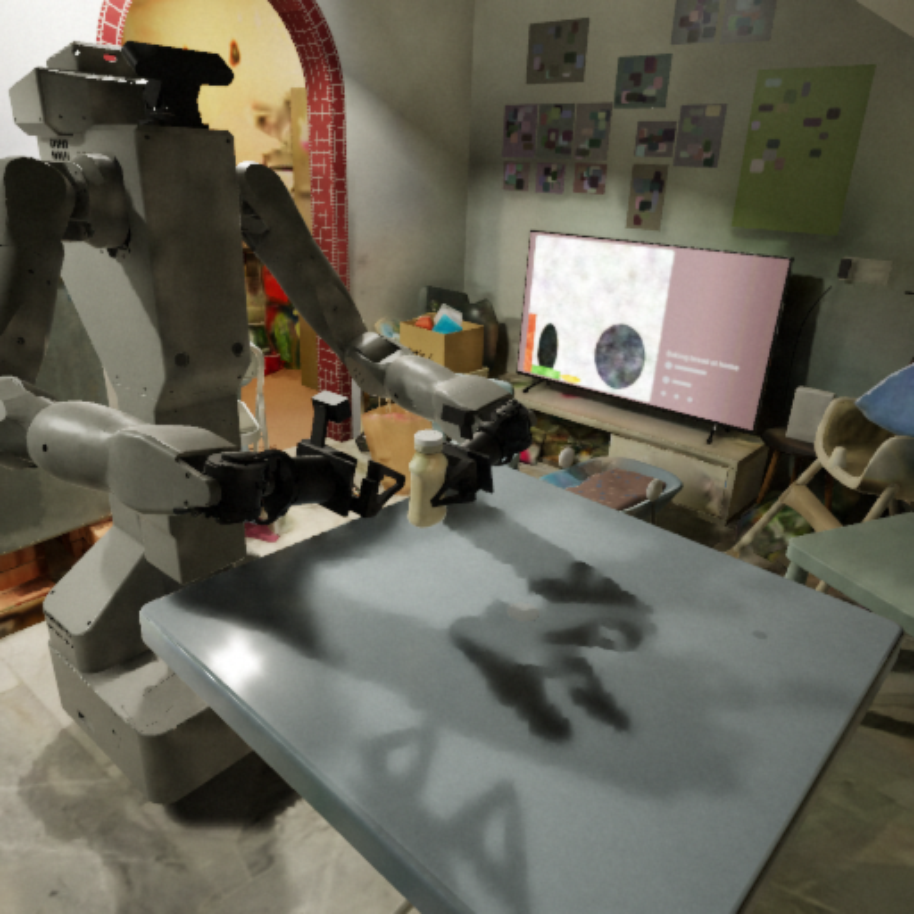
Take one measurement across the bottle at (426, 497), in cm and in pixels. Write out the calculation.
Real span ≈ 11.2 cm
Edges: (426, 528), (428, 453)
Span in the image = √((428 − 426)² + (528 − 453)²) = 75 px
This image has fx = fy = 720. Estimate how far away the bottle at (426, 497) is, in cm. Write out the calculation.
Depth = focal length × real span ÷ span in the image = 720 × 11.2 ÷ 75 = 107.5 cm
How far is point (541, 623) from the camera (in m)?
1.011
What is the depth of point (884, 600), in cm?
161.5
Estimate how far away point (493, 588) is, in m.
1.087
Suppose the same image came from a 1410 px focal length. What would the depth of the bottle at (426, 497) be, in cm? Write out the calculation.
Depth = focal length × real span ÷ span in the image = 1410 × 11.2 ÷ 75 = 210.6 cm
